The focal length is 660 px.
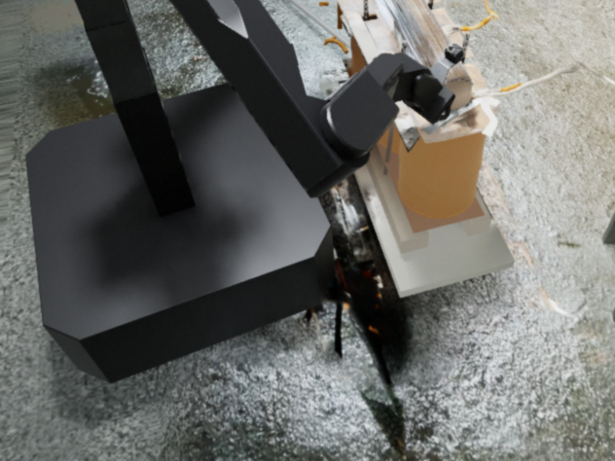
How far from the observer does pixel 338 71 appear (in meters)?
1.991

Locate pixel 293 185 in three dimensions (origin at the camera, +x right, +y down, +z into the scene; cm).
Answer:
(-3.3, -10.5, 153.8)

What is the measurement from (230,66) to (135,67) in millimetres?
409

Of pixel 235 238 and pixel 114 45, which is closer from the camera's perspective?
pixel 114 45

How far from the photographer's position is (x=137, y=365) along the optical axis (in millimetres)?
1510

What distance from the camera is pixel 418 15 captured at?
135.0cm

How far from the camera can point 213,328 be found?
4.931 feet

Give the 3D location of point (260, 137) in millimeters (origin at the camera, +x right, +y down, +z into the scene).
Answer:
(-117, -229, 1632)

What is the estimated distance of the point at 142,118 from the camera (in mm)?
1275

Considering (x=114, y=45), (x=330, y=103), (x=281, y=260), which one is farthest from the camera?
(x=281, y=260)

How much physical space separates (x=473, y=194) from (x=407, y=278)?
0.827 feet

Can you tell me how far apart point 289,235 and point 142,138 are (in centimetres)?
37.0

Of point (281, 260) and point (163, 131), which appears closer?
point (163, 131)

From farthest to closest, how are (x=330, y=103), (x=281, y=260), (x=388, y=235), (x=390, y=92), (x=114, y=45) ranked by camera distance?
(x=388, y=235) > (x=281, y=260) > (x=114, y=45) > (x=390, y=92) > (x=330, y=103)

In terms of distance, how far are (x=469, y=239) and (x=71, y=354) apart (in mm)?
922

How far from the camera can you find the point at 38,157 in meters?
1.648

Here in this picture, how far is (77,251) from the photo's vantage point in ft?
4.857

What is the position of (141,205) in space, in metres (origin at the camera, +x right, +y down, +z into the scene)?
(-0.372, -0.059, 1.538)

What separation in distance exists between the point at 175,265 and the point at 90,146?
1.429ft

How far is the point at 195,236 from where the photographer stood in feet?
4.847

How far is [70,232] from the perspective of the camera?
151.0cm

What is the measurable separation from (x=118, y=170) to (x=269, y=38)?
2.860ft

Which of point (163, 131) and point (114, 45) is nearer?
point (114, 45)
